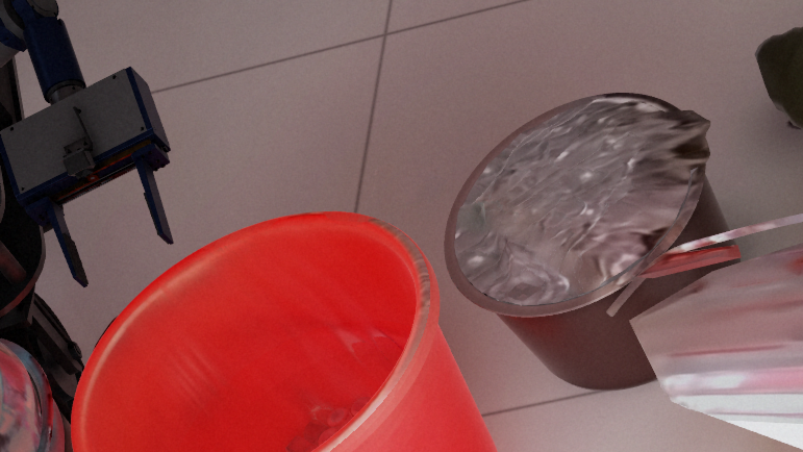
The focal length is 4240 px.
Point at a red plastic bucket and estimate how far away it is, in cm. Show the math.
Pixel: (279, 384)
Edge pixels: (72, 405), (476, 405)
Size in pixels = 476 − 72 = 404 px
True size ≈ 39.6 cm
Distance from the camera = focal length × true size / size in pixels = 4240 × 39.6 / 404 = 415.6 cm
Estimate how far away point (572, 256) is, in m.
4.198
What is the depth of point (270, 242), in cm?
422.2
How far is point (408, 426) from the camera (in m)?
4.031
